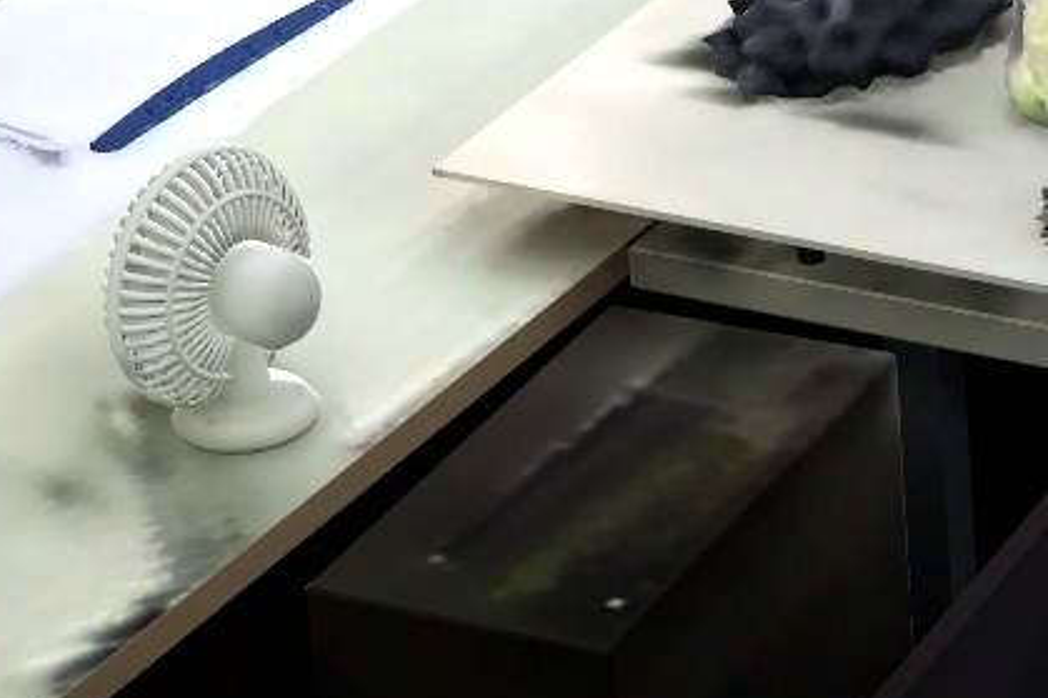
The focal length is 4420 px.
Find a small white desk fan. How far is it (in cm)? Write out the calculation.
Position in the image: (206, 306)
Endpoints: (212, 145), (212, 452)
Span in the image = 452 - 145 = 307 px
True span ~ 24.4 cm
Distance = focal length * true span / span in the image = 4420 * 24.4 / 307 = 351.3 cm
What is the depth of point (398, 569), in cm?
336.7
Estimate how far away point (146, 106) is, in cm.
413.7
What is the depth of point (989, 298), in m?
3.583
